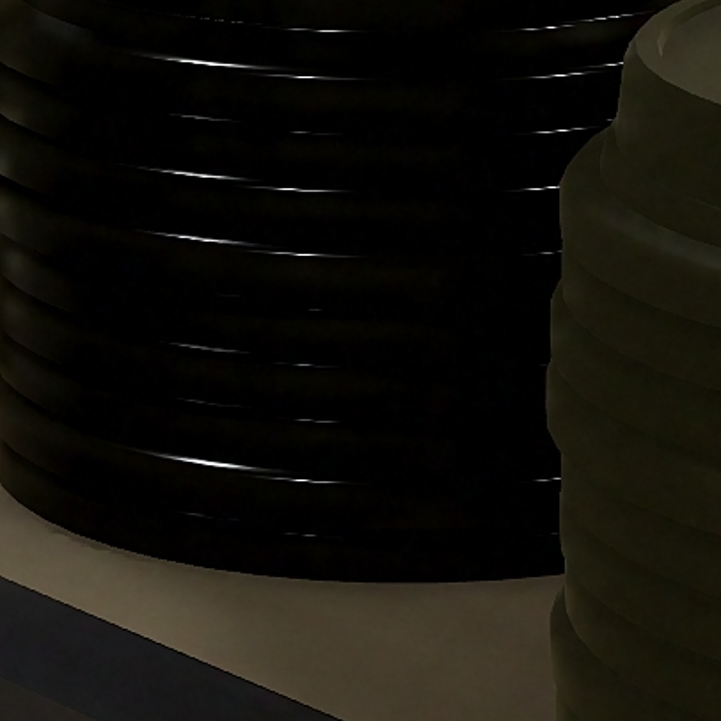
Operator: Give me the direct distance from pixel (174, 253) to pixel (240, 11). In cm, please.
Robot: 2.5cm
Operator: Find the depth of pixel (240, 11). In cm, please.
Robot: 49.0cm
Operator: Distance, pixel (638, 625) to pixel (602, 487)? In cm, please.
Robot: 1.3cm
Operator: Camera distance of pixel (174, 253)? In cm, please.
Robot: 49.4cm
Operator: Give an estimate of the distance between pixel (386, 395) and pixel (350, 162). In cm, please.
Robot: 2.4cm
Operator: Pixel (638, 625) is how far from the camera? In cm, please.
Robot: 43.5cm
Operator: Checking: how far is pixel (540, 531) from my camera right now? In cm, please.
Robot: 49.9cm
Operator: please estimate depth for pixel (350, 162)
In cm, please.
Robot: 48.7cm
